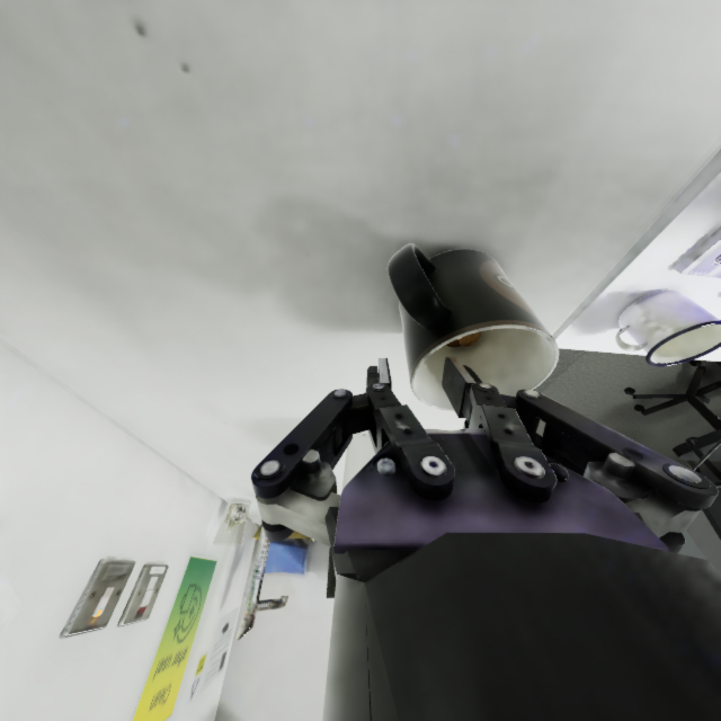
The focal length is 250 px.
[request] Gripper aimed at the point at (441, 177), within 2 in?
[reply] no
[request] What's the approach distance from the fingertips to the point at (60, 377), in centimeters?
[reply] 11.3
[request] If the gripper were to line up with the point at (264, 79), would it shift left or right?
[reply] left
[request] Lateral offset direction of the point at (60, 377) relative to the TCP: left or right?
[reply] left
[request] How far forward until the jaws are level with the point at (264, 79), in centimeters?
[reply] 1.6
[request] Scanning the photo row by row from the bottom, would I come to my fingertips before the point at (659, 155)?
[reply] yes
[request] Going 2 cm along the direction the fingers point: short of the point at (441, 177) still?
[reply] yes
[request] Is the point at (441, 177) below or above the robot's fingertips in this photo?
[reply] above
